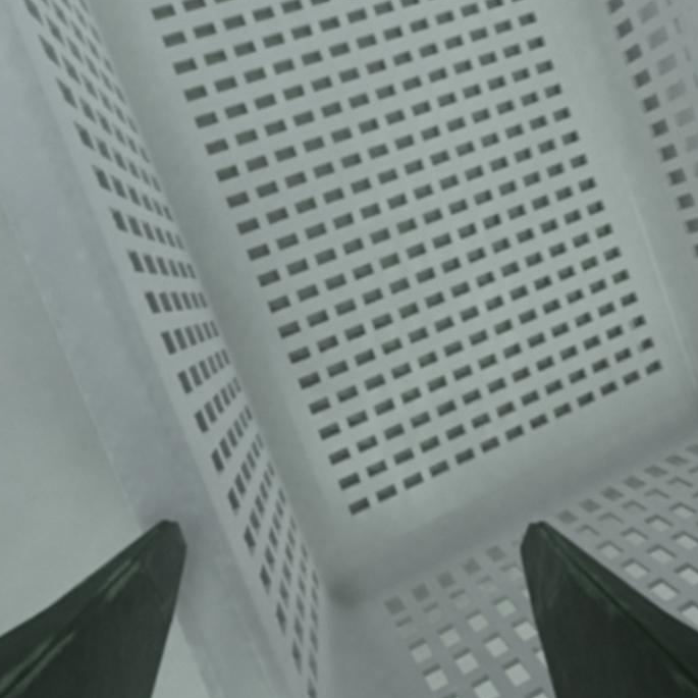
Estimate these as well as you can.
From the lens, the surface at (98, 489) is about 241 mm away.
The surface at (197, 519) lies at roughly 141 mm from the camera.
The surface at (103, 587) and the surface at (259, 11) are 237 mm apart.
